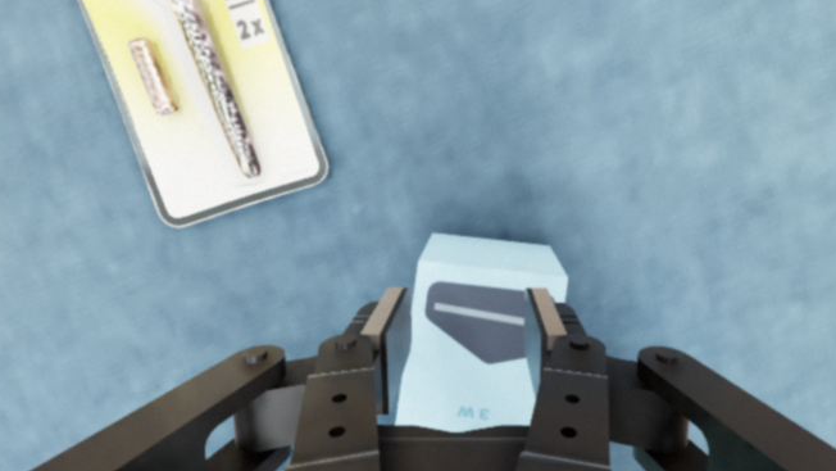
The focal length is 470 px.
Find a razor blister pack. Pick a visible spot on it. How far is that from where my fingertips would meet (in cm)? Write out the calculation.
Where the fingertips would meet: pixel (467, 323), depth ≈ 15.0 cm
Razor blister pack: pixel (259, 141), depth ≈ 26.7 cm
Forward = object depth - fingertip depth = 26.7 - 15.0 = 11.7 cm
Right of the fingertips ≈ -12.1 cm
Down from the fingertips ≈ -7.3 cm
Total distance = √(forward² + right² + down²) = √(11.7² + (-12.1)² + (-7.3)²) = 18.3 cm
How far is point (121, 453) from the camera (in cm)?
7.4
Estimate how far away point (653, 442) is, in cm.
10.2
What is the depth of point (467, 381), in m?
0.215
